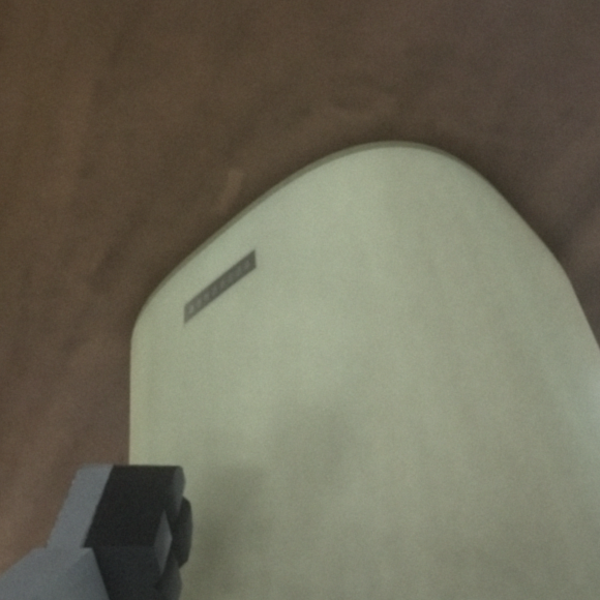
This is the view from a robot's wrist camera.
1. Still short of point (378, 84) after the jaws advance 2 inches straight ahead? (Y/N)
Y
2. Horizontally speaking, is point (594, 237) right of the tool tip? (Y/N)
Y
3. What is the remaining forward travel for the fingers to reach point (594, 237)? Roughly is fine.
roughly 5 inches
